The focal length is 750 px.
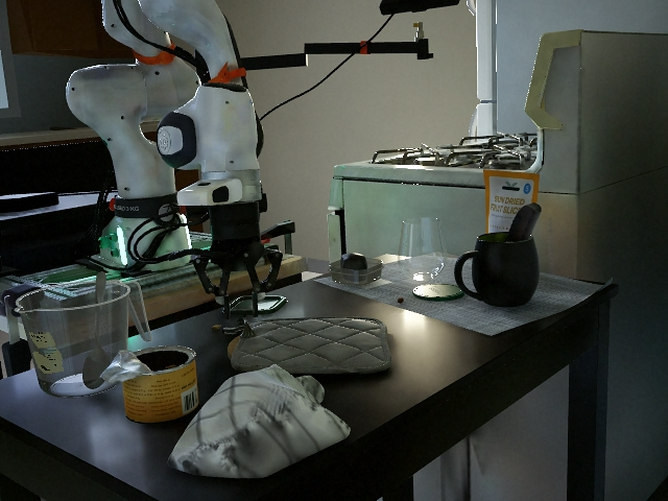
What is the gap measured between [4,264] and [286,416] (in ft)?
3.302

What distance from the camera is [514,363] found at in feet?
3.435

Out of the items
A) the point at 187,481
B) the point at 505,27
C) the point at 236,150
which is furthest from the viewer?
the point at 505,27

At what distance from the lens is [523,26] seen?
2.291 metres

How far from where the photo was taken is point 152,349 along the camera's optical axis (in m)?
0.900

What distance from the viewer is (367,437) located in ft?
2.577

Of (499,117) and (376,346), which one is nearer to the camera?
(376,346)

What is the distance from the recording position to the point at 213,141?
1092mm

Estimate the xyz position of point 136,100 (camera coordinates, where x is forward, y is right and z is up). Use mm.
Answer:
(1371, -362, 274)

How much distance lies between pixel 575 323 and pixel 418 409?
45.2cm

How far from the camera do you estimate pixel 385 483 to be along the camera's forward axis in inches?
33.10

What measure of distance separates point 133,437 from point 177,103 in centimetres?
78.3

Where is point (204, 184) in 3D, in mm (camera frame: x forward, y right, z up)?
(1088, -189, 96)

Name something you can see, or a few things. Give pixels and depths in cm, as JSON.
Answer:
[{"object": "black mug", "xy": [503, 275], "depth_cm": 114.9}, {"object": "opened can", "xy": [142, 387], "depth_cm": 82.7}, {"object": "white checked cloth", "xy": [285, 418], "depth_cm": 74.3}, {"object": "green lid", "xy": [452, 291], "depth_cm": 126.3}, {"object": "clear jug", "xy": [55, 323], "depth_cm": 87.9}, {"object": "grey pot holder", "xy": [325, 344], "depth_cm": 101.4}]

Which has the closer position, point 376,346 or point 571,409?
point 376,346

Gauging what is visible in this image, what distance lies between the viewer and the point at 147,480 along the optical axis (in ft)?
2.344

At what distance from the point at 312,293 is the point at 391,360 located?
0.365 metres

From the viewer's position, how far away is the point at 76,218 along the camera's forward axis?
5.390ft
